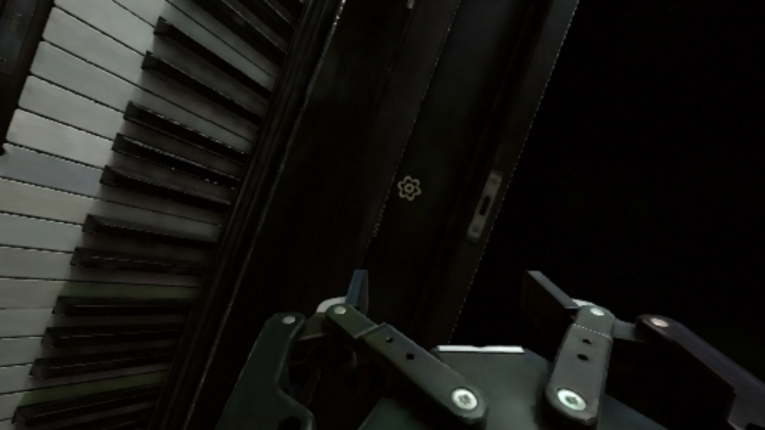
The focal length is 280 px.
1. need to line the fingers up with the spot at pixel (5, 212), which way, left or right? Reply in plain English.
Left!
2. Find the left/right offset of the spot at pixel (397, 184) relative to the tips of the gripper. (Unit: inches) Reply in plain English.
Looks like 0.9 inches to the left.
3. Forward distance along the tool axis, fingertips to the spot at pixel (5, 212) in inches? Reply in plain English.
The spot at pixel (5, 212) is 1.2 inches ahead.
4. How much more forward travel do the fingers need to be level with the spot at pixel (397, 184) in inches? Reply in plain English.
4.2 inches from the fingertips.
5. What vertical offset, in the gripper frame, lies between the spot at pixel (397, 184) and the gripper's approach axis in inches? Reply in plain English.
Jog 1.6 inches up.
